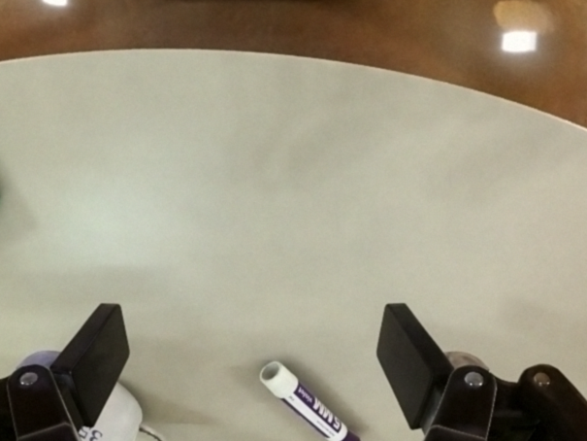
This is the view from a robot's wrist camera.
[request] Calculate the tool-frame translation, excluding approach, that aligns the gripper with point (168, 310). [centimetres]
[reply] 4.9 left, 3.9 down
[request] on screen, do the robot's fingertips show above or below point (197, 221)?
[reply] below
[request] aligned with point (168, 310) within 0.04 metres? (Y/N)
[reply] N
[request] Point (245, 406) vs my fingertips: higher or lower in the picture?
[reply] lower
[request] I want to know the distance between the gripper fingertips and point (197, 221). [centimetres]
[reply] 6.2
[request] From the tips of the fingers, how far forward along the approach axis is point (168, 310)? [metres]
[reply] 0.065
